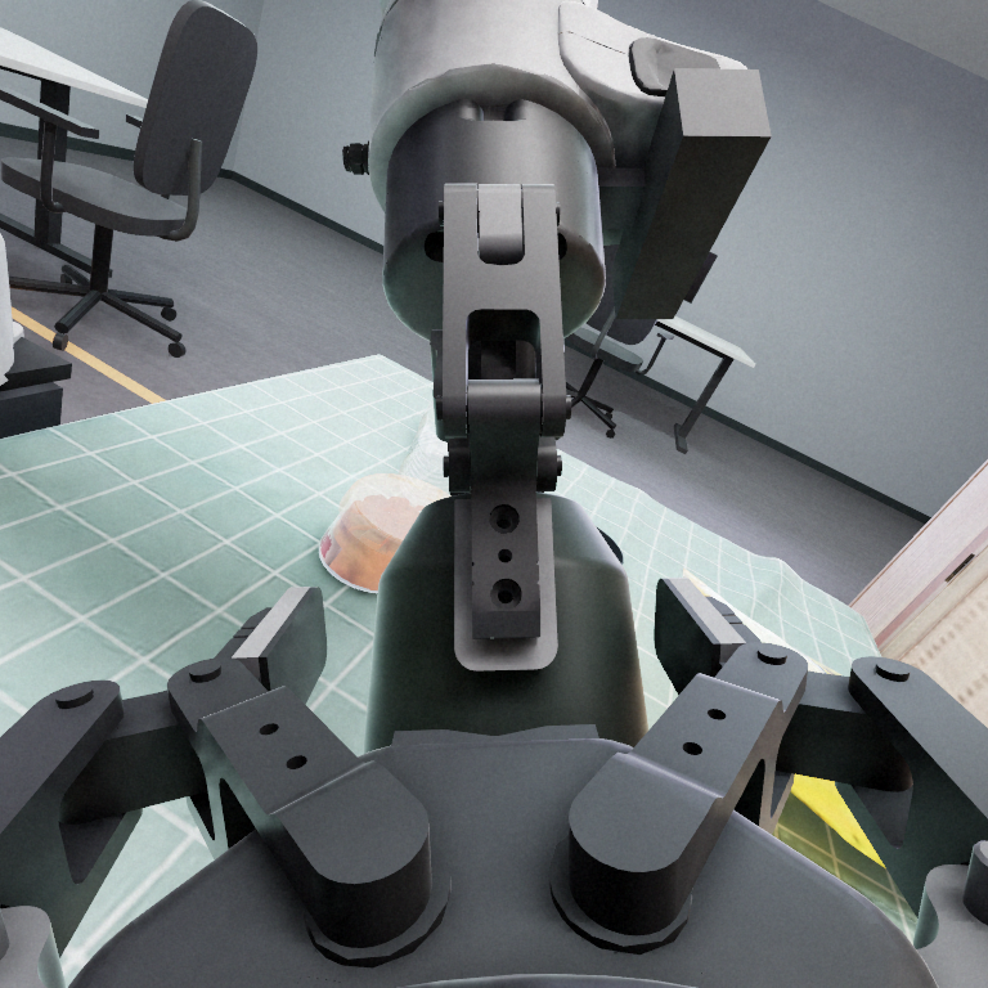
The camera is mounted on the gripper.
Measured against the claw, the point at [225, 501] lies left.
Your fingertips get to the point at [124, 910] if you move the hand thirteen centimetres to the left, twelve centimetres down and two centimetres forward.
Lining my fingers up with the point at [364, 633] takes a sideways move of eight centimetres to the left.
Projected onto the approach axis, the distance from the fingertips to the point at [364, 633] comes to eighteen centimetres.
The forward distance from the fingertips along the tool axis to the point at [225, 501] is twenty-five centimetres.
